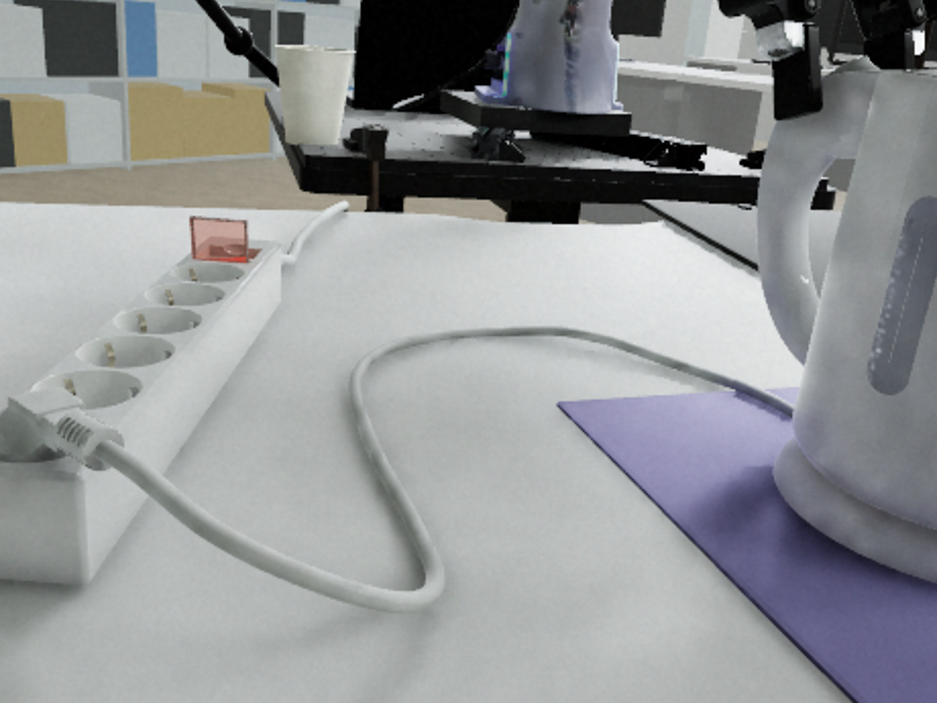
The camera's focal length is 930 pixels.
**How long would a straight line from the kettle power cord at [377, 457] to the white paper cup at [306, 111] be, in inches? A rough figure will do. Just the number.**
28

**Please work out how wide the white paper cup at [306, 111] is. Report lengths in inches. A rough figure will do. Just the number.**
3

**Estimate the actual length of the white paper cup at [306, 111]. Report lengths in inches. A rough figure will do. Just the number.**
4

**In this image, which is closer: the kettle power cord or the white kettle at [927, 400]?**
white kettle

